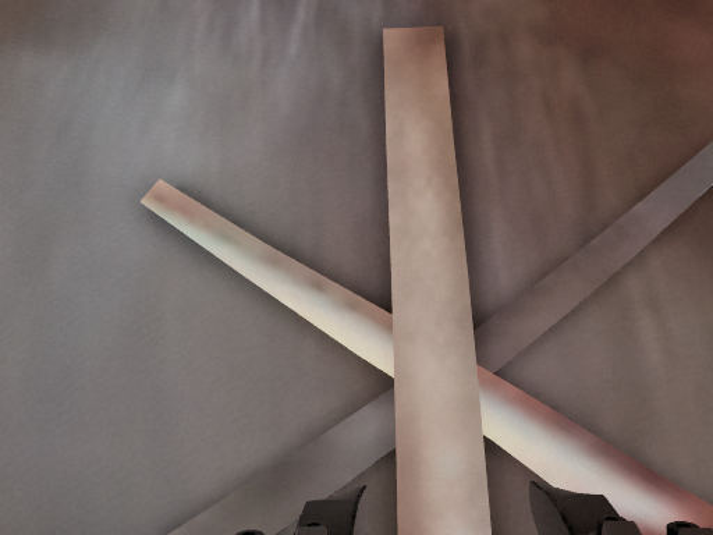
> Can you tell if pixel (347, 28) is closer to the camera than pixel (451, 376)?
no
> Pixel (244, 454) further away than pixel (497, 144)?
no
> Is the distance from the camera to pixel (348, 294) smaller than the distance from the camera to pixel (141, 87)?
yes
